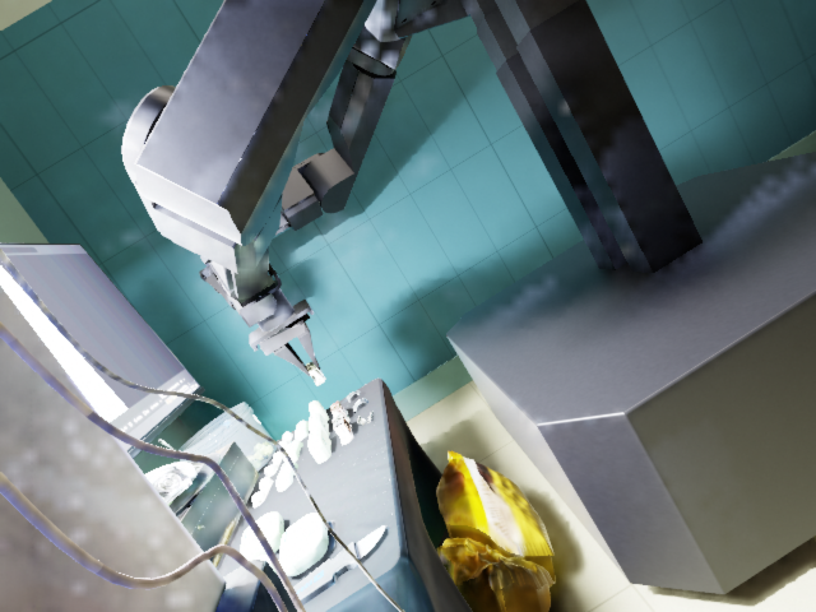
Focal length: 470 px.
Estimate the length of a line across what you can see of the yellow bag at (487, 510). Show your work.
Actual size ≈ 15.7 cm
Endpoints: (437, 489), (548, 535)
Apparent size = √((548 − 437)² + (535 − 489)²) = 120 px
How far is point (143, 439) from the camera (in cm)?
59.1
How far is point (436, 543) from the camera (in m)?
0.74
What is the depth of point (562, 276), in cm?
84.9
